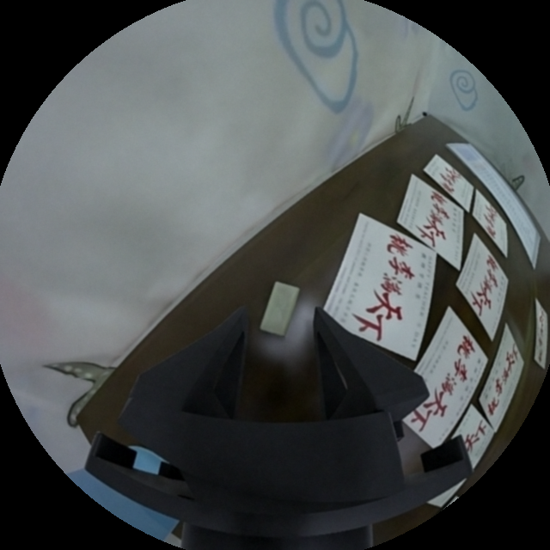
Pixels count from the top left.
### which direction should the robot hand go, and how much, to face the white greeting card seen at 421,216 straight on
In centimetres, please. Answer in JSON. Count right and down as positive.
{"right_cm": 15.5, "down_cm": -4.8}

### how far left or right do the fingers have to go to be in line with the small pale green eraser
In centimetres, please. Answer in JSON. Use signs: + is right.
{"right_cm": -0.2}

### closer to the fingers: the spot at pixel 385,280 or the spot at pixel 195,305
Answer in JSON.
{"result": "spot at pixel 195,305"}

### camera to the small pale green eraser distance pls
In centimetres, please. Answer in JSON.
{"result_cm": 13.5}

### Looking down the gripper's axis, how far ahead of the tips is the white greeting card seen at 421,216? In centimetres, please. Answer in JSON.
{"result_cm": 9.6}

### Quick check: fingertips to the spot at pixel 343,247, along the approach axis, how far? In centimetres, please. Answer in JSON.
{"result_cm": 6.3}

